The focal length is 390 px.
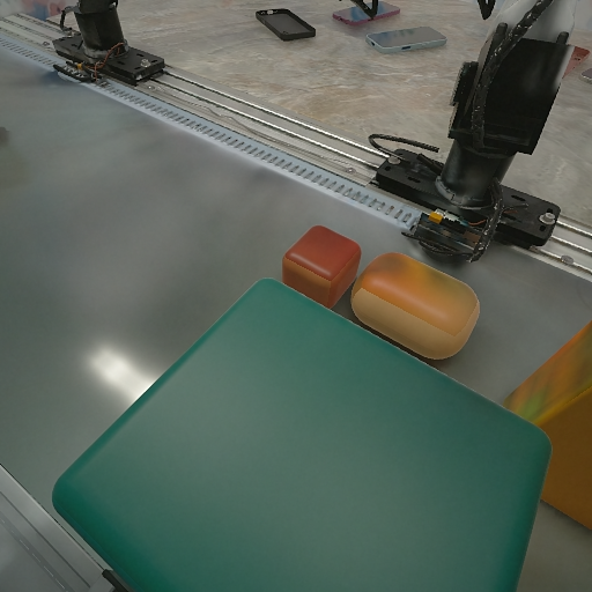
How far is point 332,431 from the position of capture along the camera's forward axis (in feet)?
0.53

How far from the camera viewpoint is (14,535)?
24.2 cm

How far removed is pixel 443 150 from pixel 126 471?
21.05 inches

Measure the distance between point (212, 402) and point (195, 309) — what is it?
19.4 centimetres

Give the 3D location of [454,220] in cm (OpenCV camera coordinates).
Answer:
(17.6, -8.4, 43.6)

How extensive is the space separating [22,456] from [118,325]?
0.11 metres

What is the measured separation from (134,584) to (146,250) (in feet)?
1.03

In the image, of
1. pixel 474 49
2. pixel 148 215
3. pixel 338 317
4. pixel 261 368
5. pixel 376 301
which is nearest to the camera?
pixel 261 368

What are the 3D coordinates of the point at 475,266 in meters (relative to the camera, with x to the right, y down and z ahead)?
(0.182, -0.030, 0.398)

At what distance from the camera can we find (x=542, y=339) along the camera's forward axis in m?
0.35

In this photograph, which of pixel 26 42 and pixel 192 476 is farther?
pixel 26 42

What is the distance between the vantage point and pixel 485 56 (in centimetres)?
36.2

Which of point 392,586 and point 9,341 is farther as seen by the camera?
point 9,341

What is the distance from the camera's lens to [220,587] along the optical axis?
0.420 ft

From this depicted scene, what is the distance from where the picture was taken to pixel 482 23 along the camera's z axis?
0.86 metres

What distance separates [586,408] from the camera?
190mm

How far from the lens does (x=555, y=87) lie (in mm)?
348
